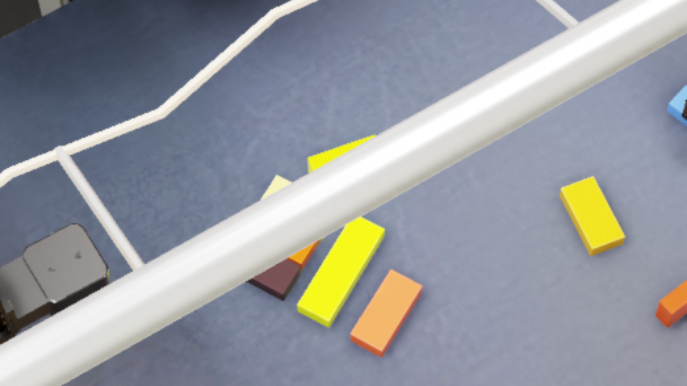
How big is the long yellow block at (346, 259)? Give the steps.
True size ≈ 9.2 cm
Edge pixels: (311, 318), (370, 222)
Size in the image = √((370 − 311)² + (318 − 222)²) = 113 px
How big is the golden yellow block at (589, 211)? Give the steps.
True size ≈ 5.9 cm
Edge pixels: (574, 182), (609, 249)
Size in the image = √((609 − 574)² + (249 − 182)²) = 76 px
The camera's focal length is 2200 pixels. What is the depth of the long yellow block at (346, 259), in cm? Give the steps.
Distance = focal length × true size ÷ size in the image = 2200 × 9.2 ÷ 113 = 179.1 cm
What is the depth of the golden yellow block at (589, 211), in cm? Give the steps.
Distance = focal length × true size ÷ size in the image = 2200 × 5.9 ÷ 76 = 170.8 cm
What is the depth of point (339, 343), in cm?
170.3
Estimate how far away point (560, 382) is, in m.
1.675
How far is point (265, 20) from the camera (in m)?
0.744
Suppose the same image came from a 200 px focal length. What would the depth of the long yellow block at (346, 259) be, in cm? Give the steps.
Distance = focal length × true size ÷ size in the image = 200 × 9.2 ÷ 113 = 16.3 cm
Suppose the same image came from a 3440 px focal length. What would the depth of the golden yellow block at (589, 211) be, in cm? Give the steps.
Distance = focal length × true size ÷ size in the image = 3440 × 5.9 ÷ 76 = 267.1 cm
